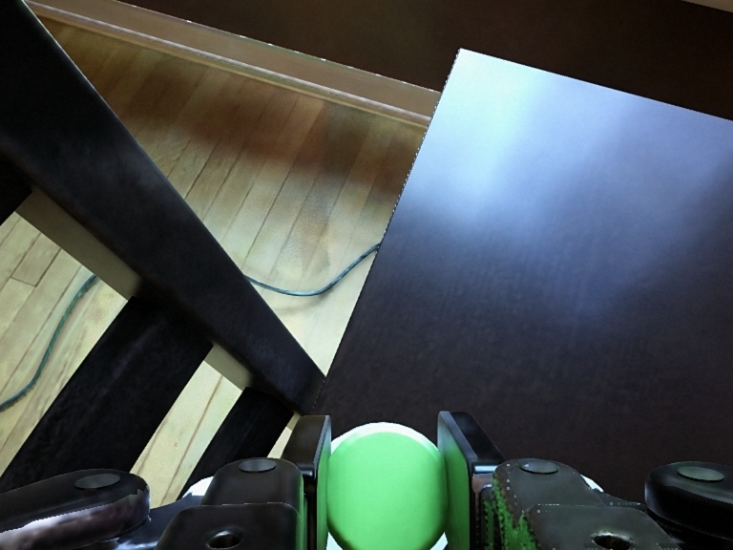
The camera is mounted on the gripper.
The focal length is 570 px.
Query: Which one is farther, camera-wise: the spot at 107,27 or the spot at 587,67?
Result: spot at 107,27
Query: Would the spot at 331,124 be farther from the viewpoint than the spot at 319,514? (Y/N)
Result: Y
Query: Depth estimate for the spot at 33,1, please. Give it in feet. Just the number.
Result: 4.9
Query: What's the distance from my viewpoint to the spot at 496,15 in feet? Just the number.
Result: 3.4
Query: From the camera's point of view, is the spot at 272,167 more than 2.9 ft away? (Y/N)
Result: Y
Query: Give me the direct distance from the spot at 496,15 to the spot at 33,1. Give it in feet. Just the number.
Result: 4.0
